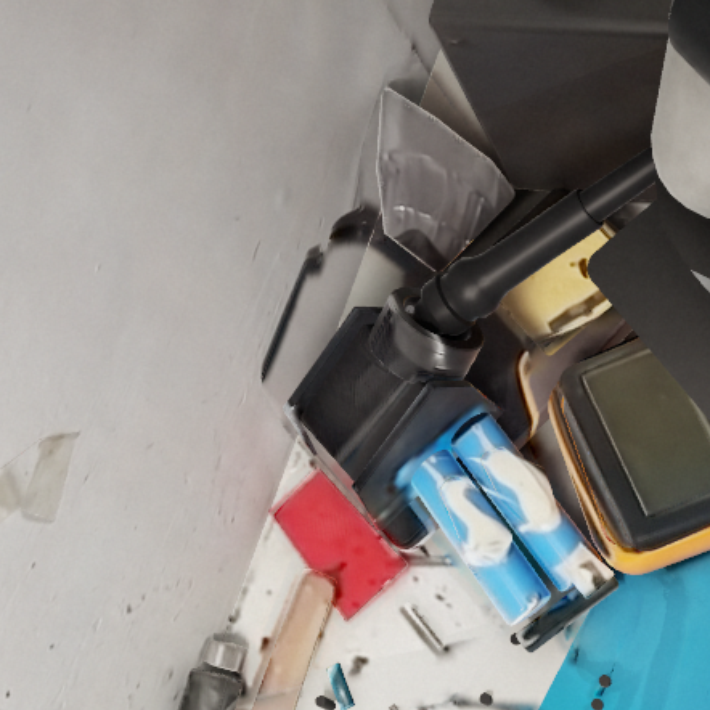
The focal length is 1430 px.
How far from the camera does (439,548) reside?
0.566 metres

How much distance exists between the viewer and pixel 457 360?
0.519 m

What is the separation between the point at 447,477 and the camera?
1.774ft

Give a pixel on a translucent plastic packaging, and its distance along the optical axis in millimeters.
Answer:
[420,191], 586 millimeters

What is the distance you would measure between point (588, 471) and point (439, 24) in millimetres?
170

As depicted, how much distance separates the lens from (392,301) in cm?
52.4

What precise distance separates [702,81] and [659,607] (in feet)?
0.852

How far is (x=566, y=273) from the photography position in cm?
57.3

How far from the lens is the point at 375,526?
0.559 metres

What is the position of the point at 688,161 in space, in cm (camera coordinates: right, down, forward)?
(7.8, -4.5, 33.2)

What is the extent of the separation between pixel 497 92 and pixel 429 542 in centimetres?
17.8

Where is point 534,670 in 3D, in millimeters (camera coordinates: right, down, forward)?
(67, 117, 535)

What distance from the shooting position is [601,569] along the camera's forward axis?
0.519 m

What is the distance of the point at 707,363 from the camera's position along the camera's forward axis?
0.390 m

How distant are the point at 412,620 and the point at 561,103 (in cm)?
20.6
